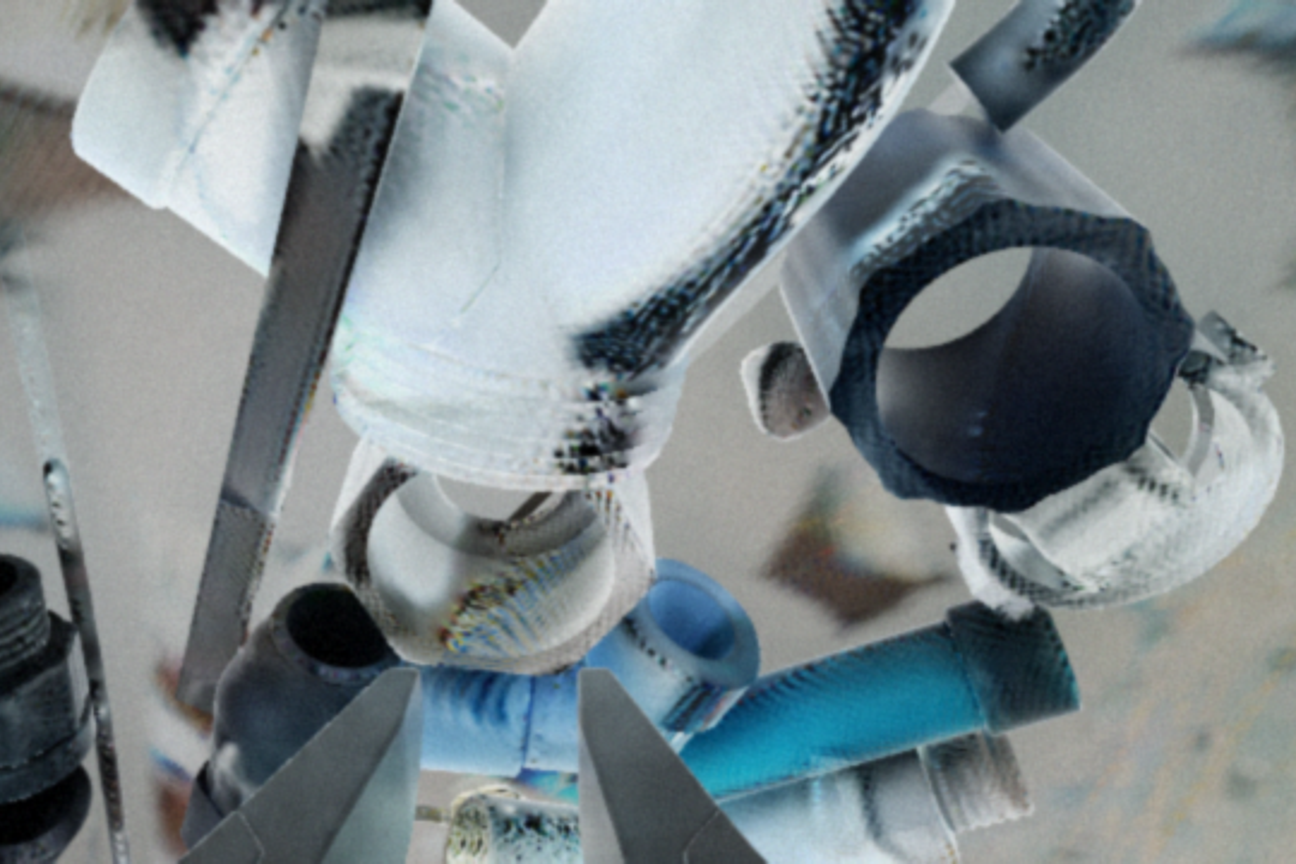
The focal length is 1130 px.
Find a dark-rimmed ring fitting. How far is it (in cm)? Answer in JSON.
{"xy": [1071, 406], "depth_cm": 15.3}
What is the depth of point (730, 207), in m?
0.125
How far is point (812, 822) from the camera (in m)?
0.209
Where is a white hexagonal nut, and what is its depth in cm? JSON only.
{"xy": [502, 606], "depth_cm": 19.2}
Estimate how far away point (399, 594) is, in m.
0.181
